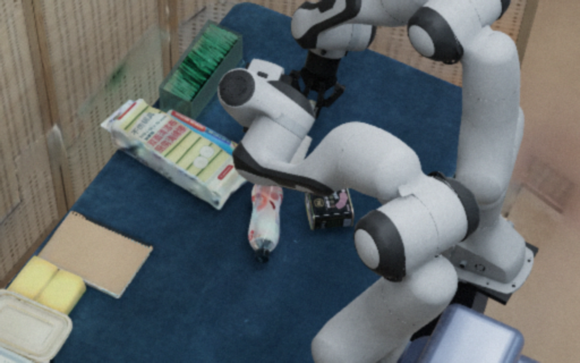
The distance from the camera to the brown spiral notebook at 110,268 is 2.86 m.
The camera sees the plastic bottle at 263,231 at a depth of 2.88 m.
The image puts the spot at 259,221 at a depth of 2.89 m.
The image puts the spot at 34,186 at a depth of 3.62 m.
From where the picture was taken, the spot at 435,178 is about 2.16 m away.
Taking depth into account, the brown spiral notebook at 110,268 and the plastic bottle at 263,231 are 0.34 m apart.
